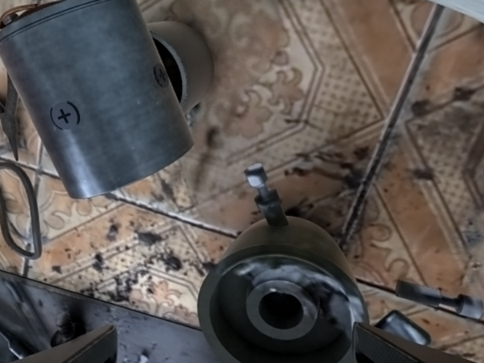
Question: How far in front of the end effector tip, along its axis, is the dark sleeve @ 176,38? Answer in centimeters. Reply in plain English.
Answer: The dark sleeve @ 176,38 is 16 cm ahead.

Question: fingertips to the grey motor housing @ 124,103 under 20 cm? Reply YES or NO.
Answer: YES

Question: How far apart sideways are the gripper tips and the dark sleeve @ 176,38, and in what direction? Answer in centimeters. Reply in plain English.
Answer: 4 cm left to line up with the dark sleeve @ 176,38.

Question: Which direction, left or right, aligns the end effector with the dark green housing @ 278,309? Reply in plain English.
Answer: The dark green housing @ 278,309? right.

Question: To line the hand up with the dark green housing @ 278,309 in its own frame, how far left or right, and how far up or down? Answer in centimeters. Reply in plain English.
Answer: To center the dark green housing @ 278,309 on the tool axis, the gripper moves 4 cm right and 9 cm down.

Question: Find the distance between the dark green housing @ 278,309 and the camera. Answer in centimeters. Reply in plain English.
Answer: 39 cm from the camera.

